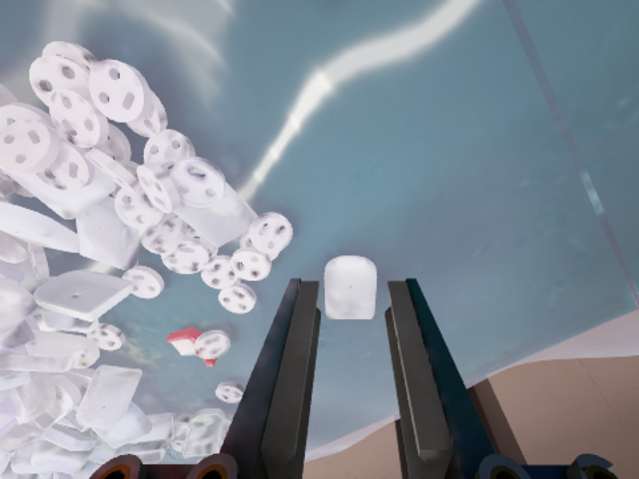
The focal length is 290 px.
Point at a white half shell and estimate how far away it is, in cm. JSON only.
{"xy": [52, 296], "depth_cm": 12.8}
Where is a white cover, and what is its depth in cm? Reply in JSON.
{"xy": [361, 304], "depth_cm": 12.5}
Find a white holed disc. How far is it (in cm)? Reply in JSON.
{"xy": [112, 88], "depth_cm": 8.8}
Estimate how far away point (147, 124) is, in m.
0.10
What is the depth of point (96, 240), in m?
0.12
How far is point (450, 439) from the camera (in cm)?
6.5
